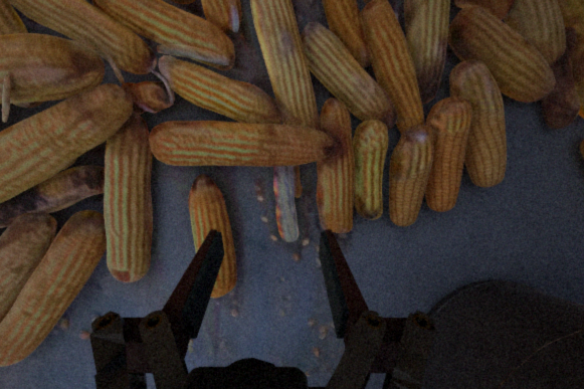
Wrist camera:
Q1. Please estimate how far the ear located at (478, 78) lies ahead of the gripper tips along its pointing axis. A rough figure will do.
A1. About 19 centimeters, forward only.

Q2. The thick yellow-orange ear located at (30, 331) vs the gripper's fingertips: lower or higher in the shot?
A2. The thick yellow-orange ear located at (30, 331) is lower in the shot.

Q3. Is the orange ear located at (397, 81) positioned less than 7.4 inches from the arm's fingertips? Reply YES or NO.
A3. NO

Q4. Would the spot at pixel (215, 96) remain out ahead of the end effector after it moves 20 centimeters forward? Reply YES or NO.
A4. NO

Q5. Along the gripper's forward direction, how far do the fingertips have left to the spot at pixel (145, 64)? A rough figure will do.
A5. 17 centimeters in the pointing direction.

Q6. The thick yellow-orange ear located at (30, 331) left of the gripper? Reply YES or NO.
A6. YES

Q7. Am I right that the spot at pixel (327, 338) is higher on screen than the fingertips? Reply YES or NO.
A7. NO.

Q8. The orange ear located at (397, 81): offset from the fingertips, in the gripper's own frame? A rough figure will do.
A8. Go 15 centimeters right, 10 centimeters up and 19 centimeters forward.

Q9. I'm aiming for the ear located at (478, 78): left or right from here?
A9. Right, as far as I can tell.

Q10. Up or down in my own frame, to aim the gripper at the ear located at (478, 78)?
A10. Shift up.

